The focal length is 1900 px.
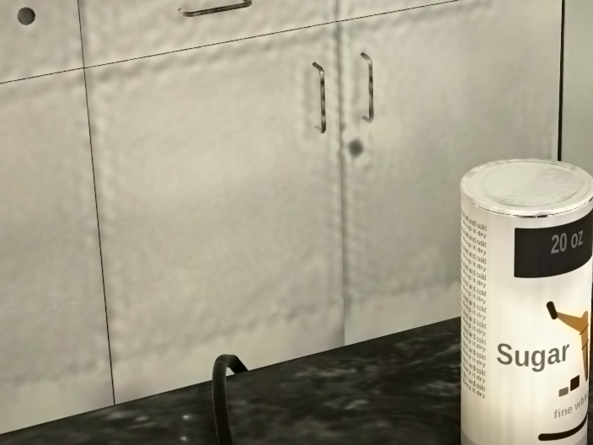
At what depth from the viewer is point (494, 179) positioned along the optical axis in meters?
1.099

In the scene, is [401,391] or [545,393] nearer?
[545,393]

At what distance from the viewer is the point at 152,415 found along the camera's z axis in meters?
1.222

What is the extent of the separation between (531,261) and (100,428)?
312 mm

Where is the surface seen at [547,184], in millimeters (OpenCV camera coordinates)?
(144, -21, 1088)

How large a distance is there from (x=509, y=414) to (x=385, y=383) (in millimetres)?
152

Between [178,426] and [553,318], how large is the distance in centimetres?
26.5

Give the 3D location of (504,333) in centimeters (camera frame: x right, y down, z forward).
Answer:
(12.0, 6.4, 109.2)

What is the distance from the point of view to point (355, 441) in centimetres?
118.4

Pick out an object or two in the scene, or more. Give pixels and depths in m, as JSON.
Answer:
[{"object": "white canister", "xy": [515, 353], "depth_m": 1.095}]

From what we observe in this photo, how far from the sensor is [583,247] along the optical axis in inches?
42.54

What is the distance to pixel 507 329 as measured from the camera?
1090 millimetres

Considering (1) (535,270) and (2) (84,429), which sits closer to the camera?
(1) (535,270)

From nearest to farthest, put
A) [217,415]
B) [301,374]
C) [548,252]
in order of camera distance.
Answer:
[548,252]
[217,415]
[301,374]

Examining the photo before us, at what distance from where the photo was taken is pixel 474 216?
3.533ft

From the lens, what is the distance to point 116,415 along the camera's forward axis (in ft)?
4.015

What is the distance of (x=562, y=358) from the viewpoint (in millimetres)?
1100

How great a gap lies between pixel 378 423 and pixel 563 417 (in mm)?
136
